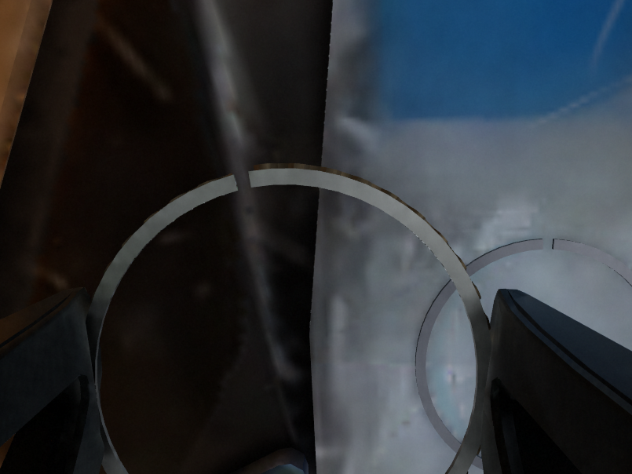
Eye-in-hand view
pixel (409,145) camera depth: 137 millimeters
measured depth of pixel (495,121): 137 millimeters
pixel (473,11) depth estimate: 133 millimeters
